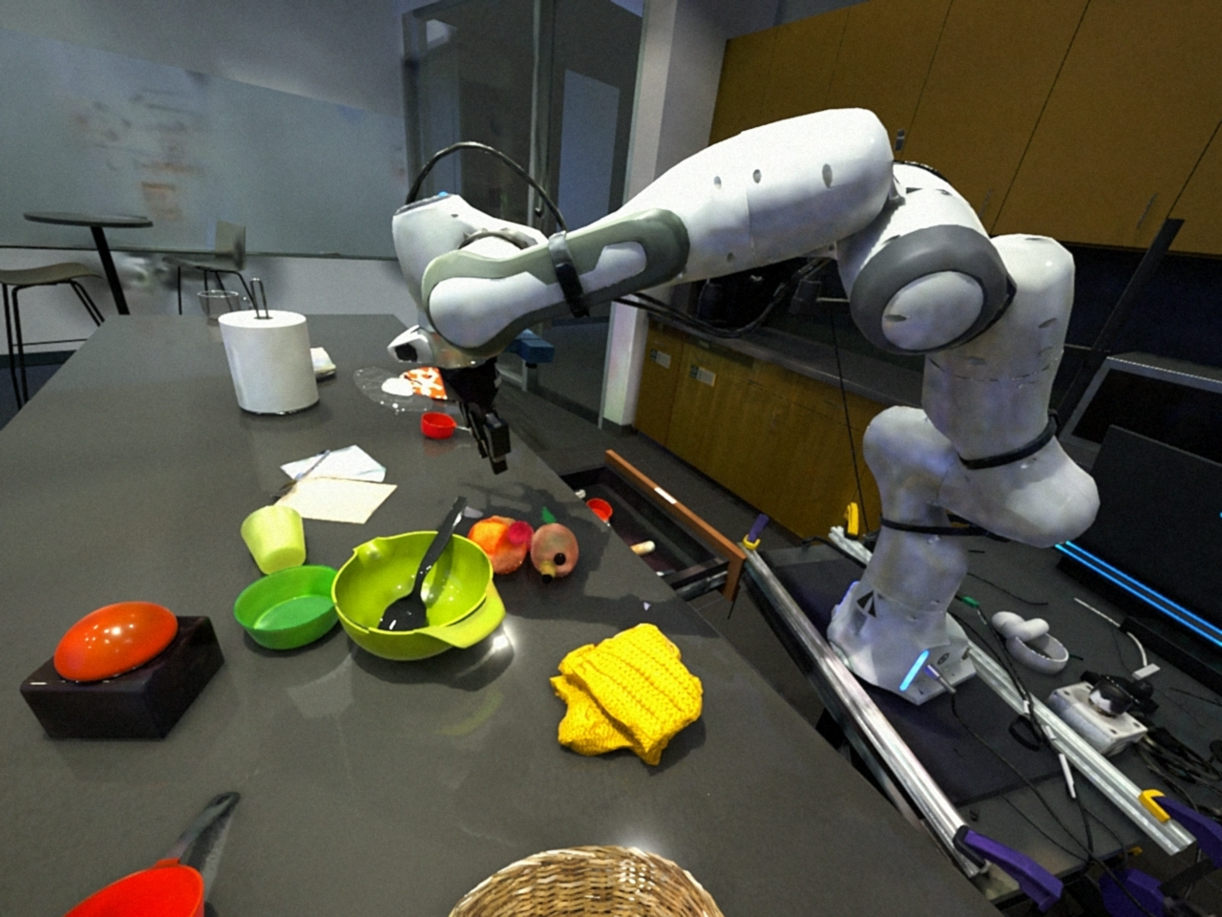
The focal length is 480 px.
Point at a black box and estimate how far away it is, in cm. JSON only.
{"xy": [132, 667], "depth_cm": 46.4}
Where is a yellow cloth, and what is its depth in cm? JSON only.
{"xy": [642, 712], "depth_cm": 51.0}
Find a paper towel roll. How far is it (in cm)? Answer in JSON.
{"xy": [282, 363], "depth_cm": 112.2}
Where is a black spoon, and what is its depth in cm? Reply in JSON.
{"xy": [399, 616], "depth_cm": 64.0}
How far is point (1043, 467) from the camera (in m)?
0.511
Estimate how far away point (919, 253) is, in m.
0.356
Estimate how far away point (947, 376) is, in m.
0.488
